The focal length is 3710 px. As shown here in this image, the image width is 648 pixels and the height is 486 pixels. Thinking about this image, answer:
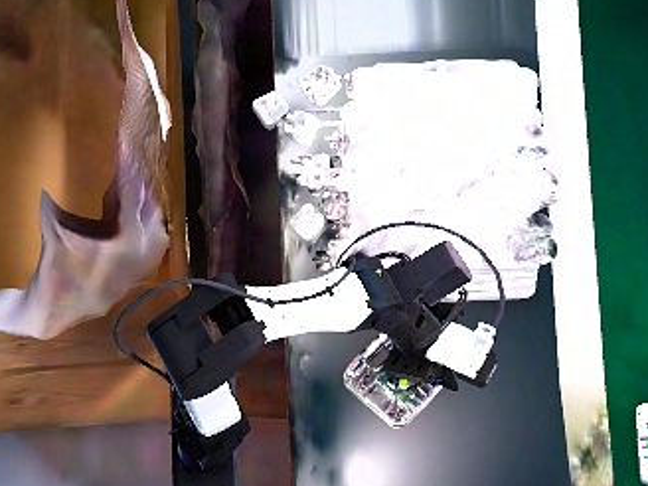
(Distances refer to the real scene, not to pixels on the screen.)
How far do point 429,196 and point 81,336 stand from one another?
0.572m

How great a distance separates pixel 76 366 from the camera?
197.41 inches

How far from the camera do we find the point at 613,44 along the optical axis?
4703 mm

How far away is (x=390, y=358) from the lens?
174.38 inches

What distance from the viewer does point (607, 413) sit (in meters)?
4.531

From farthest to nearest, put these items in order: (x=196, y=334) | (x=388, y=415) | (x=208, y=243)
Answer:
(x=208, y=243) → (x=388, y=415) → (x=196, y=334)

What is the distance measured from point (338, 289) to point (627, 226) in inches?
21.08

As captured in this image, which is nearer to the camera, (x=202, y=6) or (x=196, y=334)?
(x=196, y=334)

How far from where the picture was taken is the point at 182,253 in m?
4.767

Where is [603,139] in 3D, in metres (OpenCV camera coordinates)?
(0.351, -0.130, 4.658)

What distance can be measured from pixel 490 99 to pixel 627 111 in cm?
19.1

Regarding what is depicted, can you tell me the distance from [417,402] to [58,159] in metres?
0.779

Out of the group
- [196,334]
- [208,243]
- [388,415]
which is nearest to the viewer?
[196,334]

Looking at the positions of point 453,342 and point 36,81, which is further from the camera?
point 36,81

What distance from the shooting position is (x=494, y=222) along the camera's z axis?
445.7cm

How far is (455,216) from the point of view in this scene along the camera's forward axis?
446.9 centimetres

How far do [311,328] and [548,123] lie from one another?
23.00 inches

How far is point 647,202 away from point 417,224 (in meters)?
0.355

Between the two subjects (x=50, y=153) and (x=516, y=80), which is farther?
(x=50, y=153)

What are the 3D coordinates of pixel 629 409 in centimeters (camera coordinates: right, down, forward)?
(37.3, 20.4, 453.2)

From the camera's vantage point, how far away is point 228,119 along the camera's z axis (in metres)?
5.042

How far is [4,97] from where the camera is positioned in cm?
509.3

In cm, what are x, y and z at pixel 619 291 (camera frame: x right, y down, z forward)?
(36.5, 6.0, 458.6)
